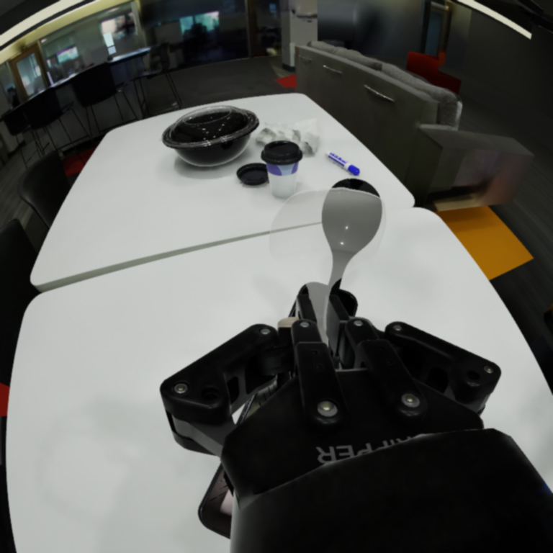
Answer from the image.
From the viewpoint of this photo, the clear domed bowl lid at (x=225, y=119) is 0.584 m away.
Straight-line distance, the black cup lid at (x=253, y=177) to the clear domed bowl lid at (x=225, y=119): 0.159 m.
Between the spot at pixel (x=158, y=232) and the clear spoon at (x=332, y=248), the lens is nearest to the clear spoon at (x=332, y=248).
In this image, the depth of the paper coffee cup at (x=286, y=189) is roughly 0.550 m.
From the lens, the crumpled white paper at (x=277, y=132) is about 0.693 m away.
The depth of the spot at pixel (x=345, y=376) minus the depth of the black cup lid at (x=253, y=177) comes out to -0.534 m.
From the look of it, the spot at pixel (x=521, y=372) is 0.308 m from the camera.
